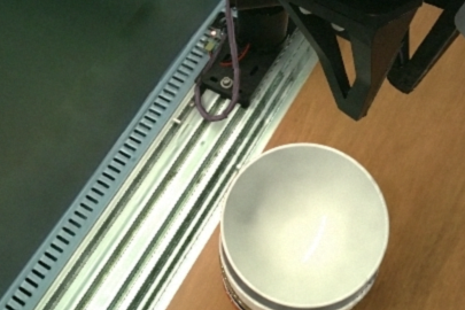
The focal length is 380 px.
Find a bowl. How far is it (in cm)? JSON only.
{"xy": [300, 256], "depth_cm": 31.0}
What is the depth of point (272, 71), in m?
0.48
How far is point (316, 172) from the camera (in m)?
0.30
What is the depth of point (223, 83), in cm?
46.1
